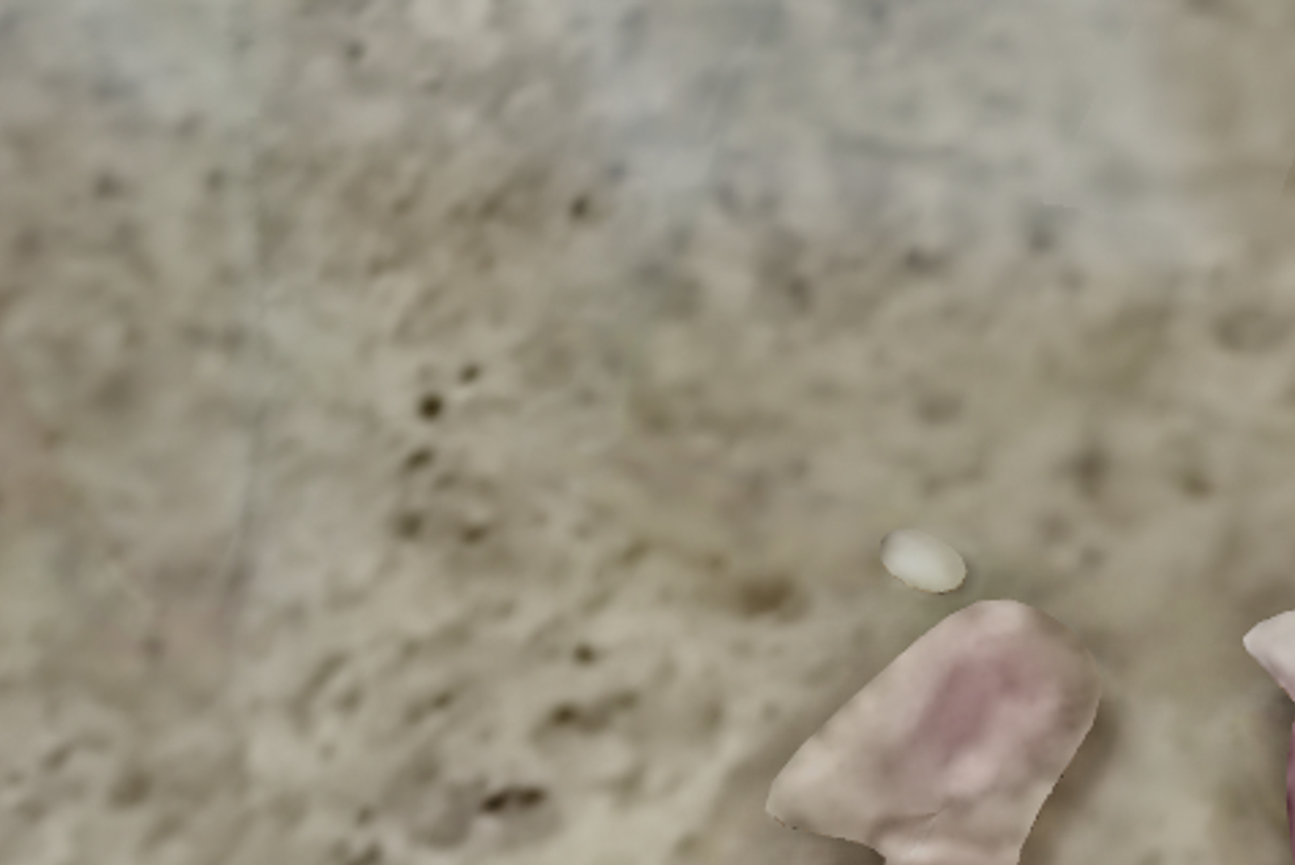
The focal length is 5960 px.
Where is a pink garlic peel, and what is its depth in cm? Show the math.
Pixel: (988, 765)
Opposite edges: (796, 752), (1027, 837)
Apparent size = sqrt((1027 - 796)^2 + (837 - 752)^2) = 246 px
Real size: about 1.8 cm
Depth = focal length * real size / apparent size = 5960 * 1.8 / 246 = 43.6 cm
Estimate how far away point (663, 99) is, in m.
0.461
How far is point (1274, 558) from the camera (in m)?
0.430
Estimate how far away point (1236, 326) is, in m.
0.439
